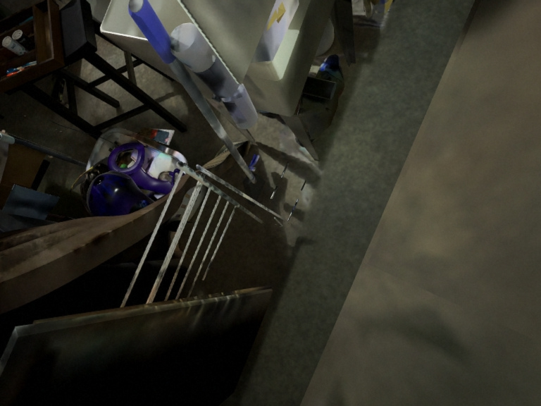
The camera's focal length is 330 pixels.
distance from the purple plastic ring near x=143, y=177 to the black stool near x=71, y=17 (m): 0.66
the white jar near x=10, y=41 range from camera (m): 1.20
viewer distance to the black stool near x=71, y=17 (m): 1.26
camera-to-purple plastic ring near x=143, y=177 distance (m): 1.46
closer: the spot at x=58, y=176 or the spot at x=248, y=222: spot at x=248, y=222
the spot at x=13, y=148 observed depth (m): 1.39
